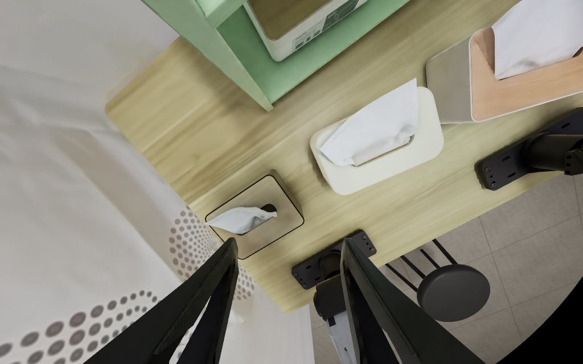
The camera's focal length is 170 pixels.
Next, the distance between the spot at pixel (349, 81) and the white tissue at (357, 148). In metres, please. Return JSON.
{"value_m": 0.152}
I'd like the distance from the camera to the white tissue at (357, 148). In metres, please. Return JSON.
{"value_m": 0.259}
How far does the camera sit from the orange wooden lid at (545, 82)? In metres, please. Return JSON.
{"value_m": 0.245}
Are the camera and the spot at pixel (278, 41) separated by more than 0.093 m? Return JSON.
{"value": true}
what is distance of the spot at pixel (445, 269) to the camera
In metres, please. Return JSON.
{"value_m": 0.789}
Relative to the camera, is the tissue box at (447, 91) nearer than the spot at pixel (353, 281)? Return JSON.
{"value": false}
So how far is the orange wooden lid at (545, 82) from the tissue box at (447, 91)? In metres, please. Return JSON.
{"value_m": 0.111}
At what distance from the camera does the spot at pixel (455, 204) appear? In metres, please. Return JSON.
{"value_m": 0.386}
